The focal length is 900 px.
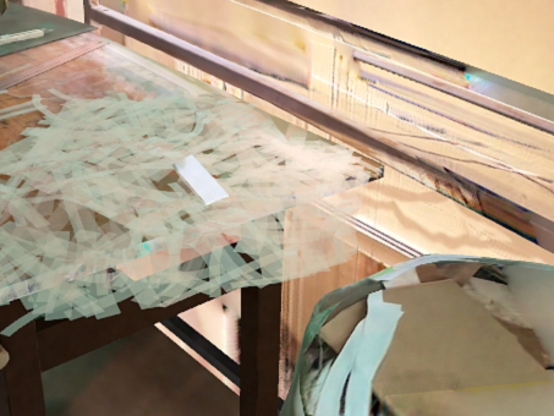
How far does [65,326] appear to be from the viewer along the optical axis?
1.111 metres

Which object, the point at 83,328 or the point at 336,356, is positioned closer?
the point at 336,356

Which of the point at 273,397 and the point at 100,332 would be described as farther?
the point at 273,397

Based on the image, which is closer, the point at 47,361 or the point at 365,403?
the point at 365,403

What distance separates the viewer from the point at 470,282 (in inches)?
36.55

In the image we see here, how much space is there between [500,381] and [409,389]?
8.4 cm

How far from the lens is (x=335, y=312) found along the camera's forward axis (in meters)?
0.899

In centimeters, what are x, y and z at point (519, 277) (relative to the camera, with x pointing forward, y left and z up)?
(93.9, -25.4, -7.3)

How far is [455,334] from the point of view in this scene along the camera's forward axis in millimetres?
845

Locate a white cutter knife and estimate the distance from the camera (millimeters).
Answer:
(29, 34), 1592 millimeters

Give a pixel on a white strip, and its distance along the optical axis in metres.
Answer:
[195, 169], 1.100 metres

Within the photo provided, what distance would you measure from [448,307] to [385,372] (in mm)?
126

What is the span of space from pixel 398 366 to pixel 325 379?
0.216 feet

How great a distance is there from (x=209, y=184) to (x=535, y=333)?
0.417m

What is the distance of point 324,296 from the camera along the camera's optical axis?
3.107 ft

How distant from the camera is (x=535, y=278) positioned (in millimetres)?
937

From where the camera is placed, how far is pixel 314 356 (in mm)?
848

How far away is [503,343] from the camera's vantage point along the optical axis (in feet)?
2.740

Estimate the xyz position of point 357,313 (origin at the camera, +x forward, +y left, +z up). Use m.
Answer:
(0.876, -0.079, -0.103)
